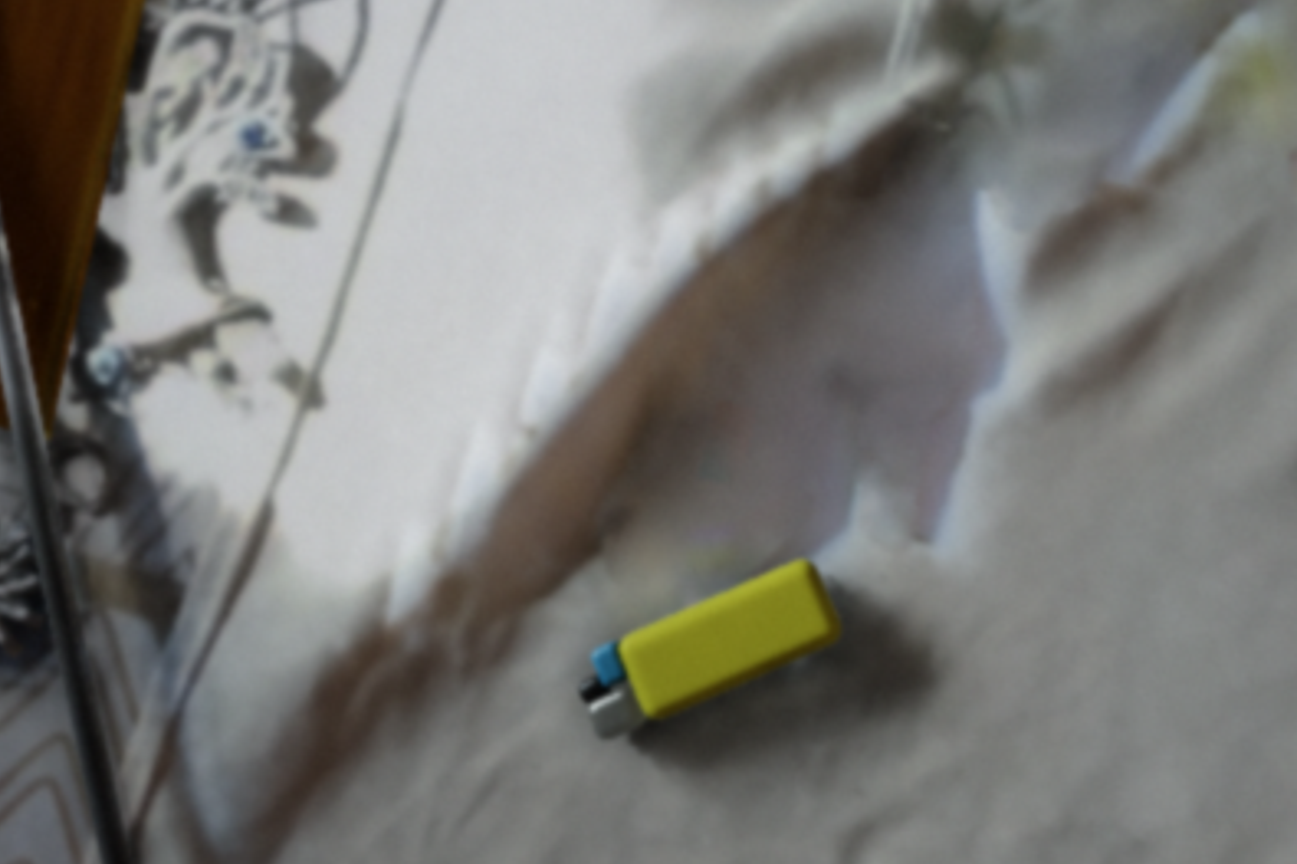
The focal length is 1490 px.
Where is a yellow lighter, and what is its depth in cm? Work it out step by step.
Location: (737, 635)
Edges: (586, 702), (830, 595)
Size in pixels = √((830 - 586)² + (702 - 595)²) = 266 px
Physical size ≈ 6.2 cm
Distance from the camera = focal length × physical size / size in pixels = 1490 × 6.2 / 266 = 34.7 cm
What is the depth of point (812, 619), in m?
0.340
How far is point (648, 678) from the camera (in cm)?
34.1
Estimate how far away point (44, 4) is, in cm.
35.7
